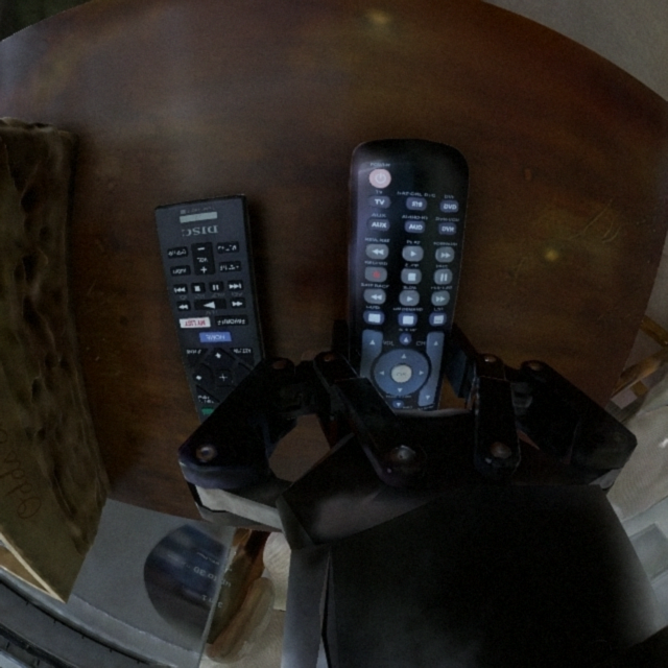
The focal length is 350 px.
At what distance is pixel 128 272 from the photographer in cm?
16.7

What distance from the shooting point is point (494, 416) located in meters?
0.088

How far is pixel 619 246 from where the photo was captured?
0.530 ft

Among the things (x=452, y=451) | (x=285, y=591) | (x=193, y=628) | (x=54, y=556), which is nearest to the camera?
(x=452, y=451)

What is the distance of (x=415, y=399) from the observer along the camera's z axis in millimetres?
163

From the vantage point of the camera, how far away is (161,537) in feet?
1.322

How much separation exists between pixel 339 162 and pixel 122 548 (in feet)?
1.678

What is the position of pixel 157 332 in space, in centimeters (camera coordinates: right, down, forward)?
(-10.3, -0.1, 18.3)

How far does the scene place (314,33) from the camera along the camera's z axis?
119 millimetres

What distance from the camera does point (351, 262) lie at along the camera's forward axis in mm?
141

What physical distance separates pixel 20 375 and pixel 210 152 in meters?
0.150

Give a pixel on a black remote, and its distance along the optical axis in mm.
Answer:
(431, 182), 121 mm

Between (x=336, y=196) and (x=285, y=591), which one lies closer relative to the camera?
(x=336, y=196)

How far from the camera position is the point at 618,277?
170 mm

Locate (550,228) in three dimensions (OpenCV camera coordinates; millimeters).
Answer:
(120, -59, 159)

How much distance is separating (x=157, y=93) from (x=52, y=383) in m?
0.174

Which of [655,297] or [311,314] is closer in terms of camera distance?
[311,314]

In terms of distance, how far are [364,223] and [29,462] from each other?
21.9 centimetres
